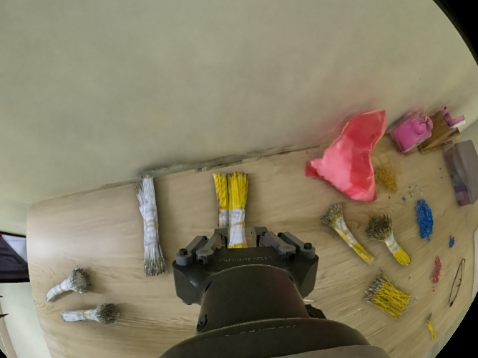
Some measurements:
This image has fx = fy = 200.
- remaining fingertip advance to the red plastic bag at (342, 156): 39 millimetres
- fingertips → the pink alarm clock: 378 millimetres
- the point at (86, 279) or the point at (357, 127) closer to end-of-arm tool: the point at (357, 127)
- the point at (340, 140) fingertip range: 200 millimetres
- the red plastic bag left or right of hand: right
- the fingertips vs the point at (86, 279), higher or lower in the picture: higher
